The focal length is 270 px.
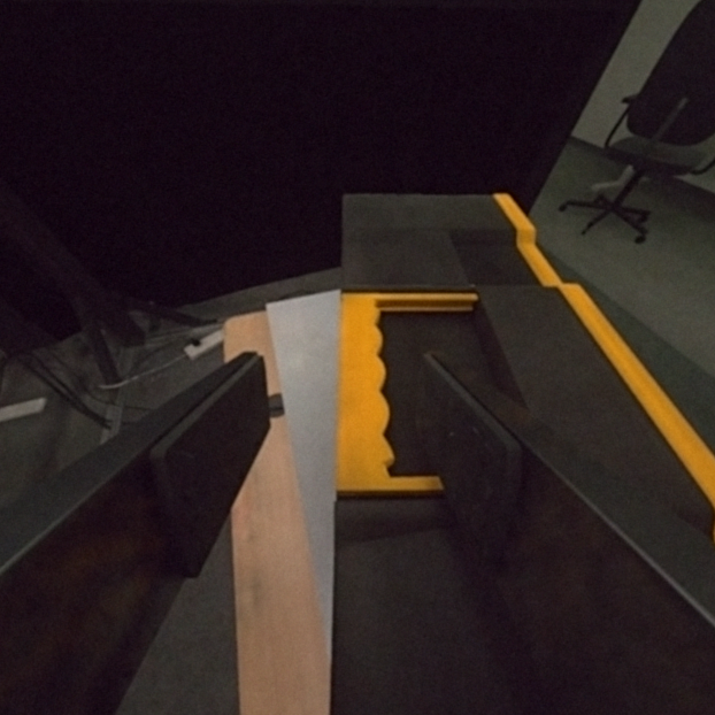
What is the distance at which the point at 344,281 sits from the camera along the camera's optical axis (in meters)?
0.18

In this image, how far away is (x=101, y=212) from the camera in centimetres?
102.3

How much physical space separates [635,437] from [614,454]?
0.01 m

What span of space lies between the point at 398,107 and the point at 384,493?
1.54 m

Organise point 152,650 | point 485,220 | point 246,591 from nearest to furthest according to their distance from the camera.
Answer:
1. point 485,220
2. point 246,591
3. point 152,650

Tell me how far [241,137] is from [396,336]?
4.202 feet

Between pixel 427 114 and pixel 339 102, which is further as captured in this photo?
pixel 427 114

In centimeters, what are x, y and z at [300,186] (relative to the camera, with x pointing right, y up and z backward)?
(-26.8, 79.5, -123.9)

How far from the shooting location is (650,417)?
11.6 cm

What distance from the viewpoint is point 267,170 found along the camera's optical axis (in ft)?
3.67

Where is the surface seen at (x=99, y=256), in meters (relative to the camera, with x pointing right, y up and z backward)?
(-1.186, 0.460, -1.208)

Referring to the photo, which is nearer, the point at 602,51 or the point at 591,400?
the point at 591,400

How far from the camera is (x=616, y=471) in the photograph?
0.336ft

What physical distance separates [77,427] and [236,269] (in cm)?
96.2

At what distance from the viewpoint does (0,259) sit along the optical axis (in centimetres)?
99.3

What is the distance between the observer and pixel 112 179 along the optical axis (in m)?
0.97

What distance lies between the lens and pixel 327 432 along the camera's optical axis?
43.0cm
